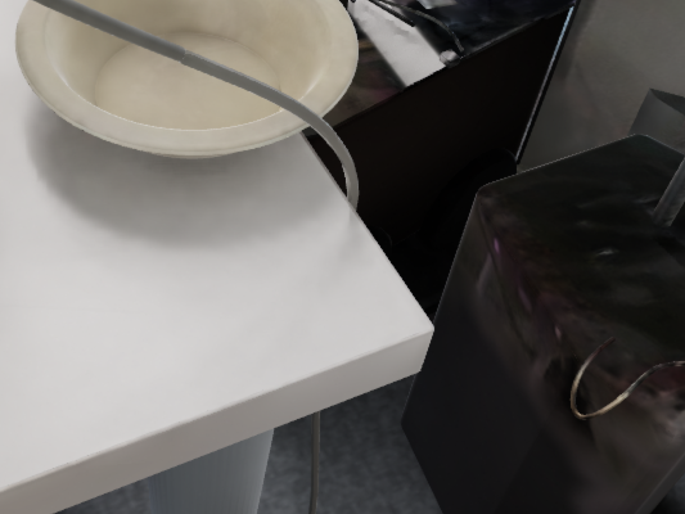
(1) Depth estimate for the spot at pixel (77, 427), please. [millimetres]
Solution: 369 millimeters
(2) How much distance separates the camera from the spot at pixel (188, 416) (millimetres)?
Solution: 378 millimeters
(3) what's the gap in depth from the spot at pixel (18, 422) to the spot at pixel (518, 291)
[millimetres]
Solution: 514 millimeters
